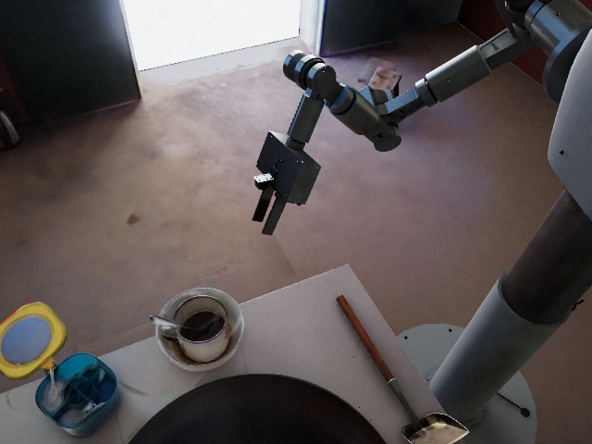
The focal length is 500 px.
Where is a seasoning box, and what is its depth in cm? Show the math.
Position in the image: (30, 351)
Opposite edges: (4, 319), (105, 419)
Size in pixels = √((105 − 4)² + (419 − 319)²) = 142 px
Actual size ≈ 26.1 cm
Depth = focal length × actual size / size in pixels = 500 × 26.1 / 142 = 91.9 cm
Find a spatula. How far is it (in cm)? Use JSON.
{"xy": [441, 423], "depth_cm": 97.7}
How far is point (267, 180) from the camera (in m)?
0.987
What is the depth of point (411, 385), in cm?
104.2
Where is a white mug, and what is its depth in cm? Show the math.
Position in the image: (202, 316)
Opposite edges: (183, 352), (220, 301)
Size in pixels = √((220 − 183)² + (352 − 301)²) = 63 px
Actual size ≈ 13.1 cm
Depth = focal length × actual size / size in pixels = 500 × 13.1 / 63 = 104.0 cm
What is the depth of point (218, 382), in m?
1.018
